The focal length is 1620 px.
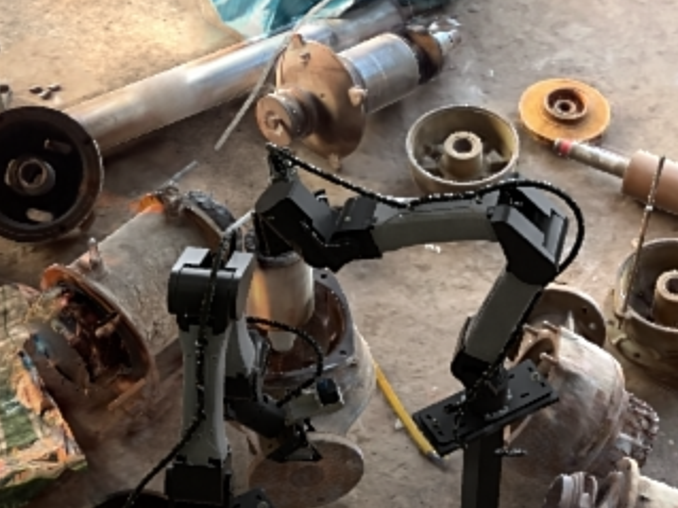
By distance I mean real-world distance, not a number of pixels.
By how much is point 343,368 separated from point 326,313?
98mm

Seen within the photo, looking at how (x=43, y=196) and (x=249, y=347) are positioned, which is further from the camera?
(x=43, y=196)

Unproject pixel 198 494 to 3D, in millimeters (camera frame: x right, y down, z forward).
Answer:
(-186, 319, 2166)

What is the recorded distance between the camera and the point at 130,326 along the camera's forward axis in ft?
8.878

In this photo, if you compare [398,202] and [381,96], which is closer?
[398,202]

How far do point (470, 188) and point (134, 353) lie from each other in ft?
2.517

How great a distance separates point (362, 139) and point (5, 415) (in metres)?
0.875

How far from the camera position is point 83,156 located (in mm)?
3159

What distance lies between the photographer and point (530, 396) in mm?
2401

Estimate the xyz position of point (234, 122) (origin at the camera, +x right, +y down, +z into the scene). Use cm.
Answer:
(-20.8, -26.5, 331.1)

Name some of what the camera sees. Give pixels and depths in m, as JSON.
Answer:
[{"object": "motor casing", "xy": [107, 341], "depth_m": 2.741}, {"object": "long metal shaft", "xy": [676, 194], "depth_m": 3.137}]

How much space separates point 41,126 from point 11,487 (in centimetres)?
75.7

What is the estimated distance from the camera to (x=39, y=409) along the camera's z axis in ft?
9.562

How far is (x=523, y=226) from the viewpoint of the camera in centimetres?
206.5

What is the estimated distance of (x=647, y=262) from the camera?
297.6 centimetres

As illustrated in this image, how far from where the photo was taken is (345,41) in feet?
11.431

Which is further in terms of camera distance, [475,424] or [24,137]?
[24,137]

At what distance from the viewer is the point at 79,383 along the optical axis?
9.284 feet
